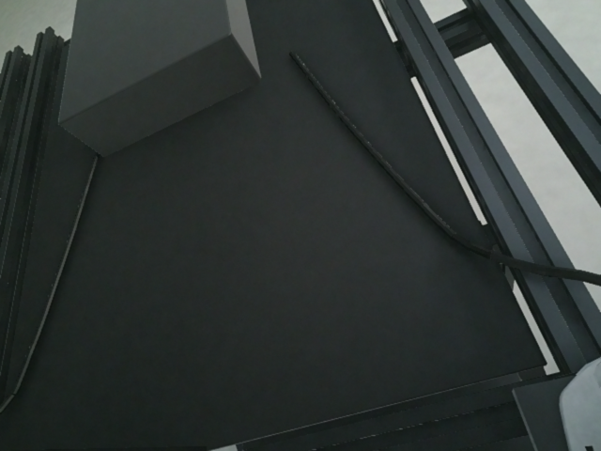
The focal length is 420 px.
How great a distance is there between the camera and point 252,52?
48.8cm

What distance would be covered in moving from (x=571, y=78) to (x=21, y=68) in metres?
0.819

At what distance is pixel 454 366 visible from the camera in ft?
0.931

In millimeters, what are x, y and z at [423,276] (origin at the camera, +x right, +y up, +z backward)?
(92, -39, -318)

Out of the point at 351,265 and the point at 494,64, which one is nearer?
the point at 351,265

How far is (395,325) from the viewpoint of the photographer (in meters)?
0.310

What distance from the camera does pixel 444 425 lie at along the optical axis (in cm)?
28.2

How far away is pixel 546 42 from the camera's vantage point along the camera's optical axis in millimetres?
335

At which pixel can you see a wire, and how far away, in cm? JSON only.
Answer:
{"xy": [87, 186], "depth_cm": 51.8}

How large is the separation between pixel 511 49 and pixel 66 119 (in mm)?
460

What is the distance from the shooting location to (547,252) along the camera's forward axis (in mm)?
270

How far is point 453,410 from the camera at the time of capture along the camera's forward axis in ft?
0.915

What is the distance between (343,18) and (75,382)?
47.1 cm

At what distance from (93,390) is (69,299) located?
0.112 meters

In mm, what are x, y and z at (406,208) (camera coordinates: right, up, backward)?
(87, 14, -347)

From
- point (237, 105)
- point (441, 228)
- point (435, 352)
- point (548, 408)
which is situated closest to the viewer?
point (548, 408)

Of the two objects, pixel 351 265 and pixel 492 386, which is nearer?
pixel 351 265

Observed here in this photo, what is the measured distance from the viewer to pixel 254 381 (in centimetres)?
33.4
